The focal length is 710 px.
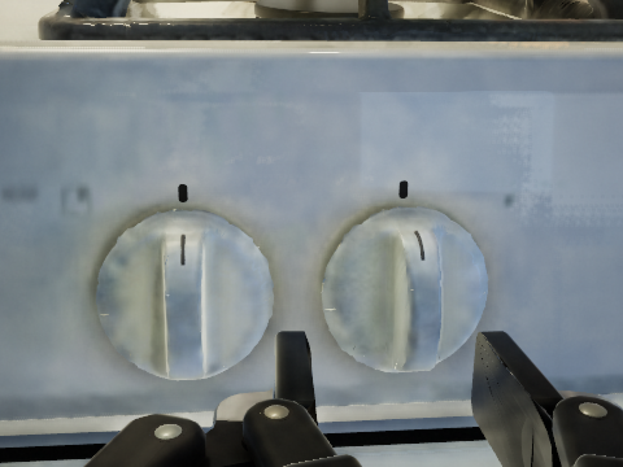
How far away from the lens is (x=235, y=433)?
0.410ft

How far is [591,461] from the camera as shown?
0.334 feet

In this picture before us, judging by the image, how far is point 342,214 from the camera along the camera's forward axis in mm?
239

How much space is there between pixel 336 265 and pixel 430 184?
0.042m

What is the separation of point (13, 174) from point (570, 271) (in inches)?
7.57

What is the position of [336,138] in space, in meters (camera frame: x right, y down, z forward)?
(0.008, -0.031, 0.233)

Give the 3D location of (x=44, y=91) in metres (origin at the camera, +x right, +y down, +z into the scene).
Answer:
(-0.083, -0.044, 0.216)

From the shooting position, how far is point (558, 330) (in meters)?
0.260

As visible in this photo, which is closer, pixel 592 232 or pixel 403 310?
pixel 403 310

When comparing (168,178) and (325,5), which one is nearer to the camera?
(168,178)

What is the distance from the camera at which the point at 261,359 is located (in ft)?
0.809

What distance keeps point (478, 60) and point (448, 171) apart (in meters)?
0.037

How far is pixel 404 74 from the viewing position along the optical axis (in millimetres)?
231

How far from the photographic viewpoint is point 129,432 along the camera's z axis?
0.114 m

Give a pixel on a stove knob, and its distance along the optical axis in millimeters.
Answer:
(406, 287), 219 millimeters

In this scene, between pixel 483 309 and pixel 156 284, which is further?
pixel 483 309

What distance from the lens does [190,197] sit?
230mm

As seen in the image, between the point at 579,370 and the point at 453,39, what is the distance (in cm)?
13.4
